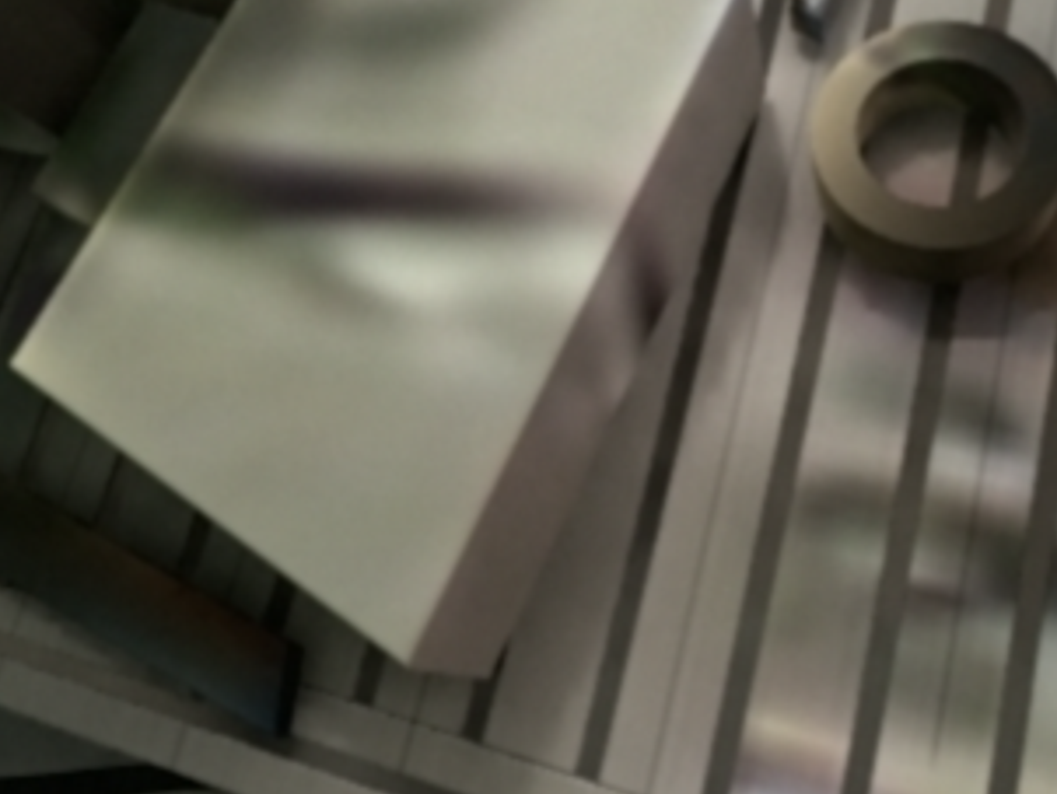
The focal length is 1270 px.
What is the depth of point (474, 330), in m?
0.420
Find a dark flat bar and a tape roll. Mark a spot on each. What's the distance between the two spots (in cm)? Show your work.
Dark flat bar: pixel (173, 631), depth ≈ 49.8 cm
Tape roll: pixel (939, 68), depth ≈ 48.5 cm
Difference across the image ≈ 36.7 cm
Depth difference = 49.8 − 48.5 = 1.3 cm
Distance = √(difference across the image² + depth difference²) = √(36.7² + 1.3²) = 36.7 cm
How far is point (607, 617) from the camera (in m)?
0.474
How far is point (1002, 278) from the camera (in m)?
0.483
